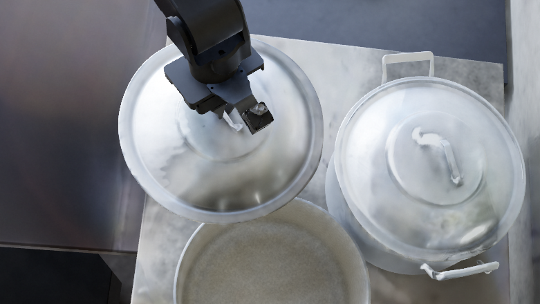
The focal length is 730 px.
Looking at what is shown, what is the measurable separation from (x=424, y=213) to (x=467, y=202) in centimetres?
6.0

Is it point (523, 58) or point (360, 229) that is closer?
point (360, 229)

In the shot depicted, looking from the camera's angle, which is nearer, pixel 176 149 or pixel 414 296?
pixel 176 149

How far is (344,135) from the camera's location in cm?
100.7

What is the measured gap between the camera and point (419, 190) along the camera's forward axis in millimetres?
955

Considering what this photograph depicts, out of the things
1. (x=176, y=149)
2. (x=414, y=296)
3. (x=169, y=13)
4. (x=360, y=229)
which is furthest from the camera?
(x=414, y=296)

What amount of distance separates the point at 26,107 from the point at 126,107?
0.491 m

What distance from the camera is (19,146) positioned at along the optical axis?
1.347m

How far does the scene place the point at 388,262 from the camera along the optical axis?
1025 millimetres

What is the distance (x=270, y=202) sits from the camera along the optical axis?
3.103 ft

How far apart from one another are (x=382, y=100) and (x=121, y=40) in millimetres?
617

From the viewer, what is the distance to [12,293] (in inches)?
68.68

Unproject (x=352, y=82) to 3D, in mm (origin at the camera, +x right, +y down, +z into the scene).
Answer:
(141, -119, 1244)

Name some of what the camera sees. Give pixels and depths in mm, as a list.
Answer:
- large aluminium pot (333, 202): 1049 mm
- domed lid (431, 164): 966 mm

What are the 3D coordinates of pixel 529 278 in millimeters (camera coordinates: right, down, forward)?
(471, 229, 1309)

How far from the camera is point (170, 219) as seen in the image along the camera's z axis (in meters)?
1.146

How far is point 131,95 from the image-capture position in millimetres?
965

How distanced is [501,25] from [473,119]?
22.39 inches
